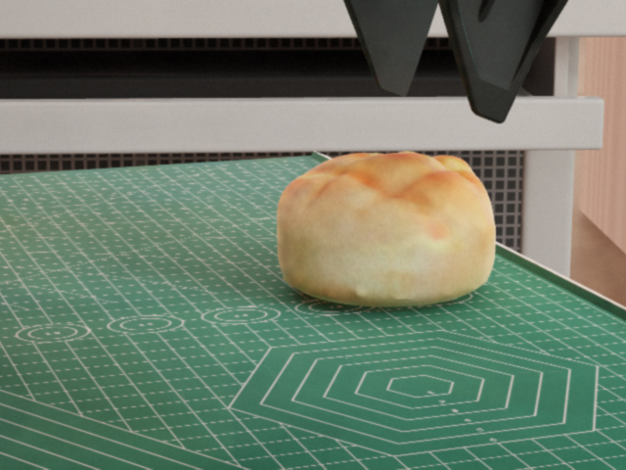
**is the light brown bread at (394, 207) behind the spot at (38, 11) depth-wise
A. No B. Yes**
A

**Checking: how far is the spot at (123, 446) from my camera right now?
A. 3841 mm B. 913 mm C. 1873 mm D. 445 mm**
D

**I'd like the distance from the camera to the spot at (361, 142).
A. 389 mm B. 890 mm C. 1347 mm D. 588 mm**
C

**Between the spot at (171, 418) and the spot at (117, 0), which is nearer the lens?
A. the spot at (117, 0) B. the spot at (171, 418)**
B

